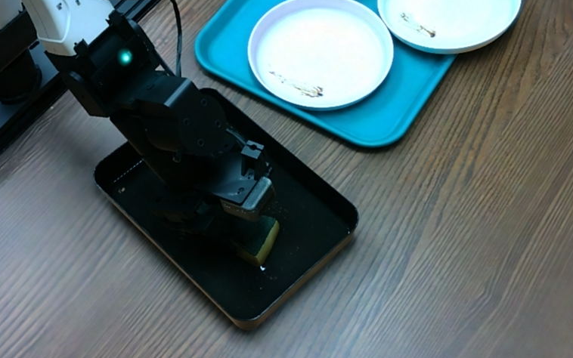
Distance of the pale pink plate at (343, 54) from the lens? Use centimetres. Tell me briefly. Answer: Around 110.4 cm.
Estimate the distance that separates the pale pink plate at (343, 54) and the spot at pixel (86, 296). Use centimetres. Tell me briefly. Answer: It comes to 44.2 cm.
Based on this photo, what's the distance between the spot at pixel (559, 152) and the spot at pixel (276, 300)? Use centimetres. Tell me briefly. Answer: Estimated: 39.9 cm.
